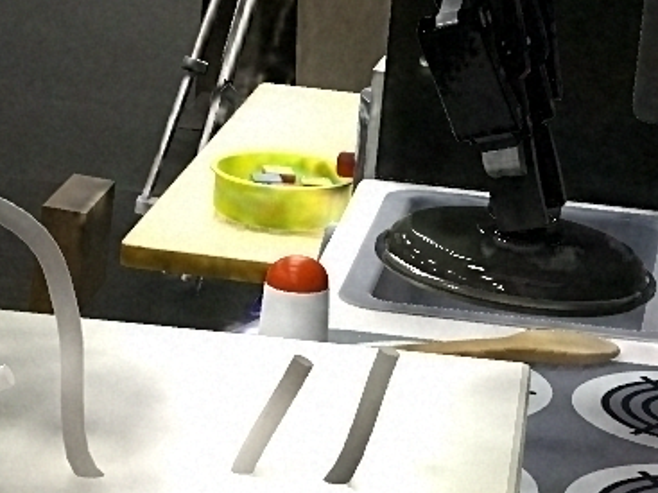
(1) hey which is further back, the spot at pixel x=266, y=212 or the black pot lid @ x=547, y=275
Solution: the spot at pixel x=266, y=212
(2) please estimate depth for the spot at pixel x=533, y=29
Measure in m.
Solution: roughly 1.065 metres
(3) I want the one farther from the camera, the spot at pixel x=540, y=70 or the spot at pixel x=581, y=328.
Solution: the spot at pixel x=581, y=328
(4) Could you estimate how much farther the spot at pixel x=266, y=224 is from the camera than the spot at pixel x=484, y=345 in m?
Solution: roughly 0.820 metres
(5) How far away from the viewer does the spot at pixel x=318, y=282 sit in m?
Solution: roughly 1.146 metres
